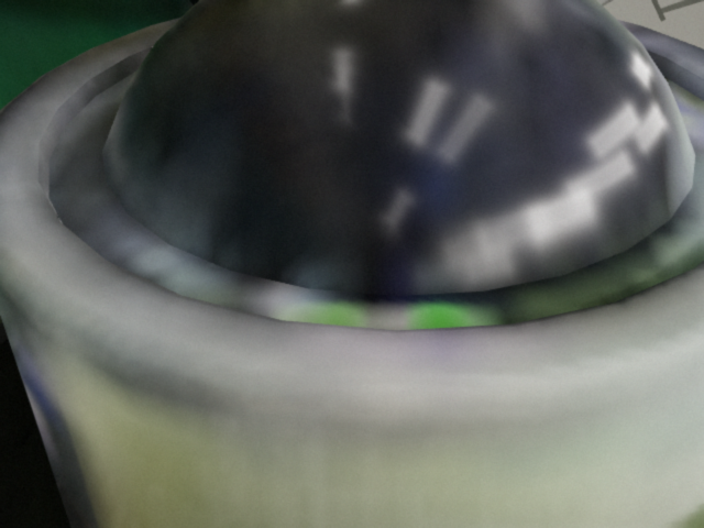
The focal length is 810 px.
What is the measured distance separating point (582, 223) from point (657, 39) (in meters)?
0.03

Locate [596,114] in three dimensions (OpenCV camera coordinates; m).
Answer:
(0.012, -0.007, 0.041)

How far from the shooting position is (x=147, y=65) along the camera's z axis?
0.157 feet

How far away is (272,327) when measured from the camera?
3.4 cm

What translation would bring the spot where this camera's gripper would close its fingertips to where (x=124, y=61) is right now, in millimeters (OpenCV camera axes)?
(-20, -28, -16)

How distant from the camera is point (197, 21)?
4.6 cm

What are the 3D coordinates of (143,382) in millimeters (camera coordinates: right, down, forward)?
(-9, 5, 34)

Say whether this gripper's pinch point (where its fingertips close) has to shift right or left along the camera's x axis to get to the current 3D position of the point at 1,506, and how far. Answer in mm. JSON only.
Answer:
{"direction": "left", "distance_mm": 27}

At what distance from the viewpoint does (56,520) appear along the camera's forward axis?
0.07m

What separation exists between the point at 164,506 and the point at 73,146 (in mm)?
24

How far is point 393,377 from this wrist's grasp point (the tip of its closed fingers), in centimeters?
4.6

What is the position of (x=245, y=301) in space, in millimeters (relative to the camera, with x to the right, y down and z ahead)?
(-5, 2, 38)

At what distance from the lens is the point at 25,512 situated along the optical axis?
6.0 cm

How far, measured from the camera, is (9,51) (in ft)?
2.02

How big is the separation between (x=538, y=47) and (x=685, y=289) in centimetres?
1.4

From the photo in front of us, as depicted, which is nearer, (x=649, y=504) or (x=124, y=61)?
(x=649, y=504)

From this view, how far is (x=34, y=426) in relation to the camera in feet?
0.20

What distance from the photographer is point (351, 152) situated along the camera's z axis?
0.04 meters

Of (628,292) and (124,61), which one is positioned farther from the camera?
(124,61)

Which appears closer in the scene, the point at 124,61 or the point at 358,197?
the point at 358,197

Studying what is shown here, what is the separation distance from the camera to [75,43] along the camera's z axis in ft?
2.35
